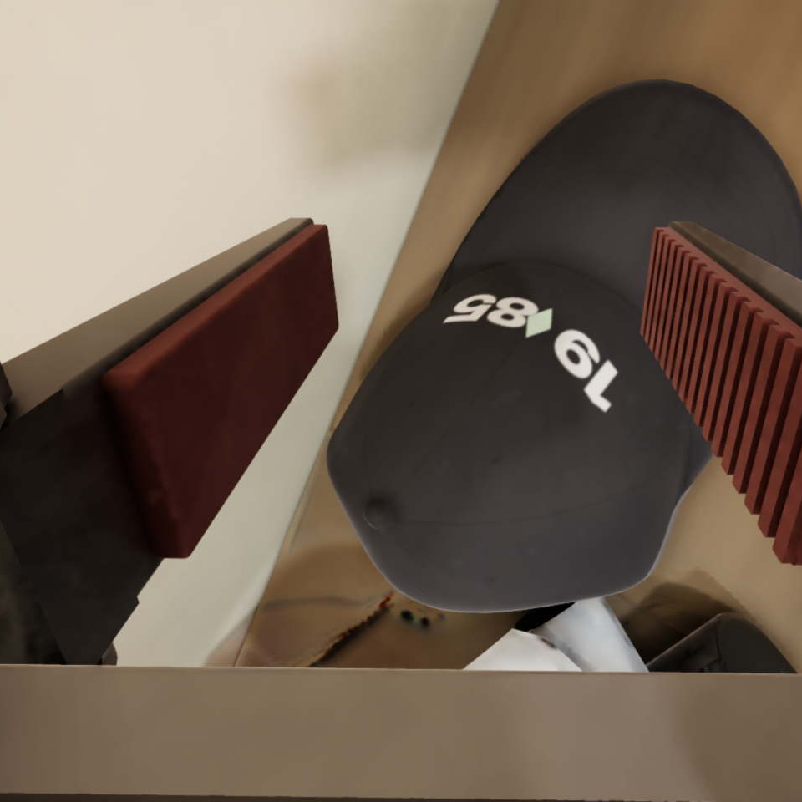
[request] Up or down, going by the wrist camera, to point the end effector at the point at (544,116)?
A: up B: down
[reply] A: up
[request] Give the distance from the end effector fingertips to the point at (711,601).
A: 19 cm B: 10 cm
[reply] A: 19 cm
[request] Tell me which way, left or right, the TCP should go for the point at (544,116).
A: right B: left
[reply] A: right
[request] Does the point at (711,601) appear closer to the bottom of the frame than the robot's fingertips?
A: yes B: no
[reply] A: yes
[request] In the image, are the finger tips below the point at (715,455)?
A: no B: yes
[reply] A: no
